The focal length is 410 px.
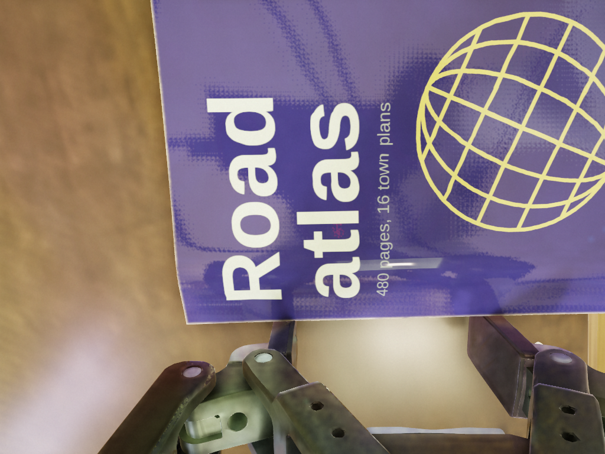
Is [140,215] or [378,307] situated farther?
[140,215]

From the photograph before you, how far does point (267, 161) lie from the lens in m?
0.124

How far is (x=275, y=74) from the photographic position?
119 mm

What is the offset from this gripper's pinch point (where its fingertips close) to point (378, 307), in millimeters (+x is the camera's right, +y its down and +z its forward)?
(-6, -11, -27)

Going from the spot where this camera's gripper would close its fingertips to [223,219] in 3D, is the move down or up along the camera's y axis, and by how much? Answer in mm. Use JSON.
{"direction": "up", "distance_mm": 40}

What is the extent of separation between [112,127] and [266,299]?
8.5 cm

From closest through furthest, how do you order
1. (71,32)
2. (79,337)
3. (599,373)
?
1. (599,373)
2. (71,32)
3. (79,337)

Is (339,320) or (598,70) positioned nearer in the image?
(598,70)

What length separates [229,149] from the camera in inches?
4.83

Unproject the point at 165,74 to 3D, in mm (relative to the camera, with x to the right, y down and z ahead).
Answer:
(-39, -43, 118)

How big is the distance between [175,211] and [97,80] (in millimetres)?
63

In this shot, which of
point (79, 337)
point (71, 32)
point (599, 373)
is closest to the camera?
point (599, 373)

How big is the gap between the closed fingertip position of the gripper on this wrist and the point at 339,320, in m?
0.016

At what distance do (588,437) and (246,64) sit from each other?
0.117m

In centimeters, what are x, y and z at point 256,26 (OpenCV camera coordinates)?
(-1.3, -5.6, 11.6)

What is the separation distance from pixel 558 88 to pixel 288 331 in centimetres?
10.9

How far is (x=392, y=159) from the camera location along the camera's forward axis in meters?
0.124

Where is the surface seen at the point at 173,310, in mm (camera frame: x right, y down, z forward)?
(-52, 33, 165)

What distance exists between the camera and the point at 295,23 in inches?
4.56

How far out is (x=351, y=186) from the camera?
126mm

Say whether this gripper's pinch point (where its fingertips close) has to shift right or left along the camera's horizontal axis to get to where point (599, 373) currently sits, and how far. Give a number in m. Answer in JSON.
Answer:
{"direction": "right", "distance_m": 0.051}

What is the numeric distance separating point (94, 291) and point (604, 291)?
184mm

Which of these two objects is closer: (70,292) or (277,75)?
(277,75)

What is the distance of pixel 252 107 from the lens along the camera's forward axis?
0.396ft

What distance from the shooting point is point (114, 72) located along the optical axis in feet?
0.483

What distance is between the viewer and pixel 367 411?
176 mm

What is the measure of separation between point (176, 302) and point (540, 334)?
14.9 cm
